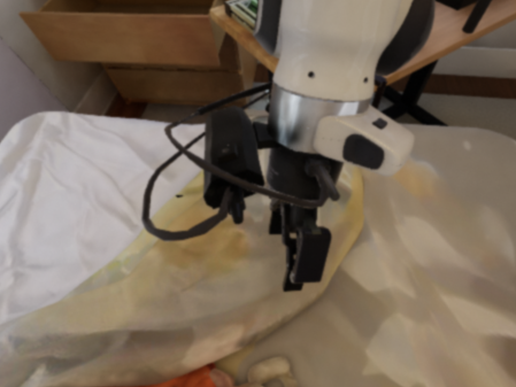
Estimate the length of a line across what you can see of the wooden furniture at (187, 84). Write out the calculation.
True span ~ 76.7 cm
Endpoints: (116, 82), (241, 87)
Span in pixels = sqrt((241 - 116)**2 + (87 - 82)**2) = 125 px
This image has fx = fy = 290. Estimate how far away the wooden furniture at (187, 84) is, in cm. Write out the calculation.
Distance = focal length * true span / span in pixels = 290 * 76.7 / 125 = 177.9 cm
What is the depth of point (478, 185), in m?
0.650
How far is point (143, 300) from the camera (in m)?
0.440
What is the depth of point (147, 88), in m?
1.739
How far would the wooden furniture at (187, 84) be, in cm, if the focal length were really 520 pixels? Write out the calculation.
Distance = focal length * true span / span in pixels = 520 * 76.7 / 125 = 319.1 cm
